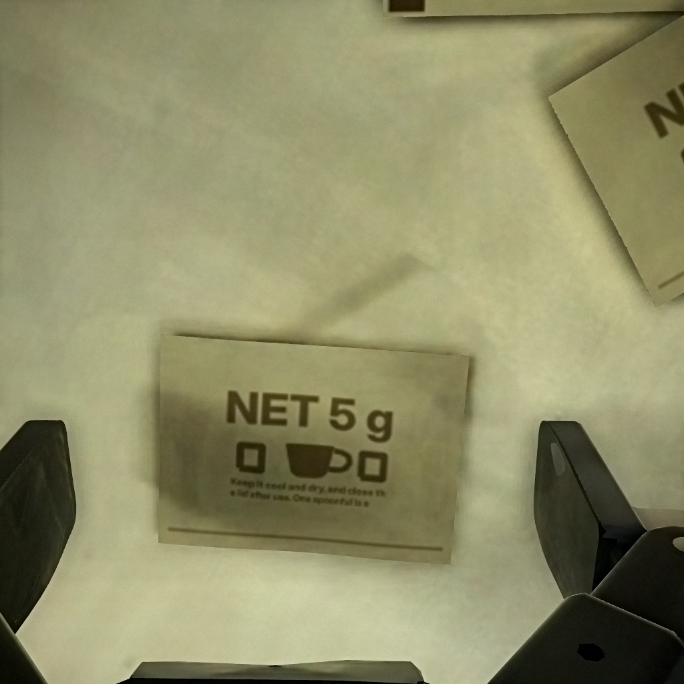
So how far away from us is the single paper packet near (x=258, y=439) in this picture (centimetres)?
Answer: 15.4 centimetres.
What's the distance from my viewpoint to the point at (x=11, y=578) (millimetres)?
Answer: 112 millimetres.
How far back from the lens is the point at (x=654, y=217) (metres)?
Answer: 0.141 metres.
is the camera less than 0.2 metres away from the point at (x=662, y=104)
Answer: Yes.
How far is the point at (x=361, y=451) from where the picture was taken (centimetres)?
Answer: 15.5 centimetres.
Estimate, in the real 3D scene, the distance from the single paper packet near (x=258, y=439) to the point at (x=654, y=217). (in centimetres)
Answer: 8.9 centimetres.
